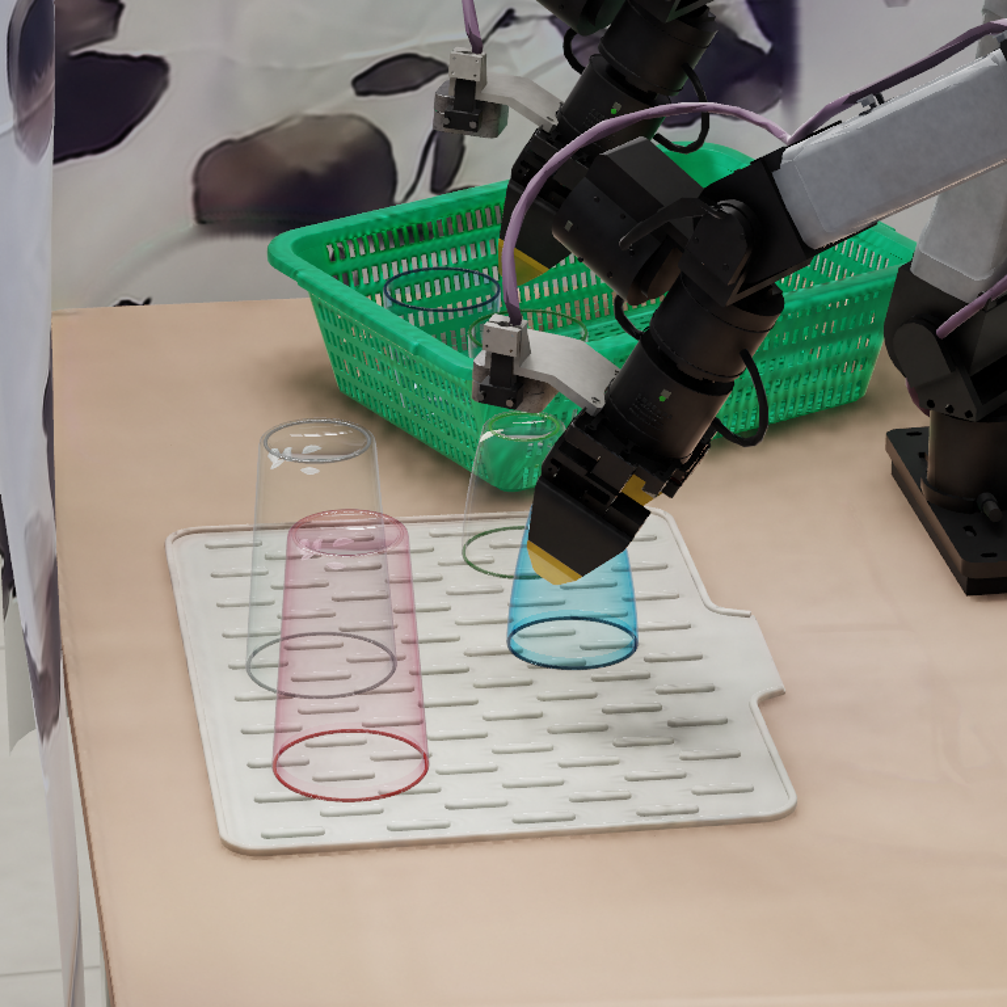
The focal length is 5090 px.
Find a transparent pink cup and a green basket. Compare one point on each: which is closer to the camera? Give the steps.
Transparent pink cup: pixel (336, 662), depth ≈ 269.2 cm
Green basket: pixel (295, 247), depth ≈ 321.5 cm
Comparison: 269.2 < 321.5
Answer: transparent pink cup
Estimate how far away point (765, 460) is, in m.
3.159
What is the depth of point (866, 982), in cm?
256.2
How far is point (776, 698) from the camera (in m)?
2.856
